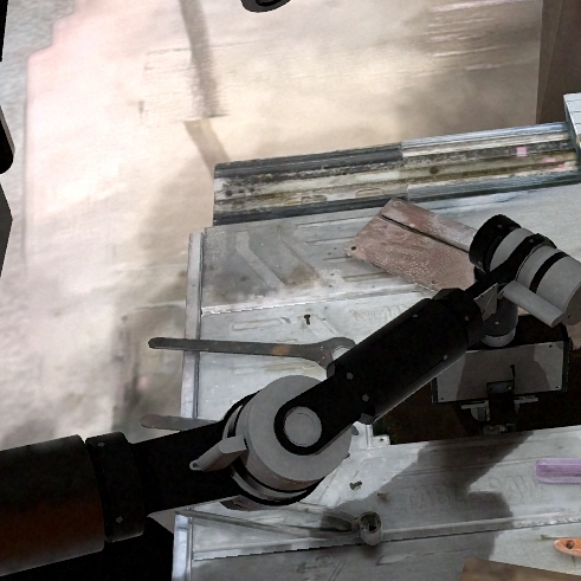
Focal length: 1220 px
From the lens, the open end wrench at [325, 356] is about 4.6ft away.
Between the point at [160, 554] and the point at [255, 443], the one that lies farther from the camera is the point at [160, 554].
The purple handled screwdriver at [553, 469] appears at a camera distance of 4.0ft.
